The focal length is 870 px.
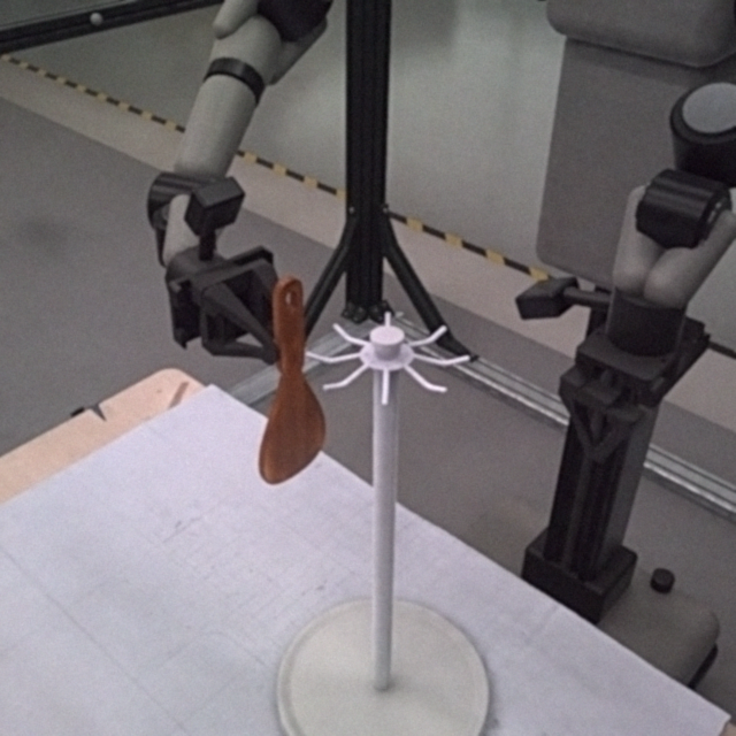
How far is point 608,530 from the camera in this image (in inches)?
54.89

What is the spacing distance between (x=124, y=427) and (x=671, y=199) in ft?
2.748

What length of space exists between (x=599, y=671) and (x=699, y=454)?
138.3 centimetres

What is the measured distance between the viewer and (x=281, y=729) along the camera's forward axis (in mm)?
831

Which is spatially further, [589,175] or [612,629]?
[612,629]

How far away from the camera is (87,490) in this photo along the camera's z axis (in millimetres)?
1089

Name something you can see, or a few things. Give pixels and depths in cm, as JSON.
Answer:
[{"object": "white hook stand", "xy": [366, 650], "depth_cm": 89.1}, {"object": "brown wooden rice paddle", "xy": [289, 442], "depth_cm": 77.7}]

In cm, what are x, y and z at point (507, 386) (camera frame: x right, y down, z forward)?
(36.9, 5.0, 228.8)

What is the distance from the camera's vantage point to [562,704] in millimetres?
856

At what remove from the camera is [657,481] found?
2.044 metres

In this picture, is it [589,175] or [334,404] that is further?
[334,404]

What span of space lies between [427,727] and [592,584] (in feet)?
2.313

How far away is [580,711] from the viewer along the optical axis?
0.851 m

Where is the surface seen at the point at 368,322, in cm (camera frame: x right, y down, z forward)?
(0.2, -13.2, 252.9)

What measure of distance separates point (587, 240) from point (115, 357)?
5.640ft

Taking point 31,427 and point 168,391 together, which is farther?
point 31,427

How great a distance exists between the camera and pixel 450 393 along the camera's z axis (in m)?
2.320

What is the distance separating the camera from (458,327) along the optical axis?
2.583m
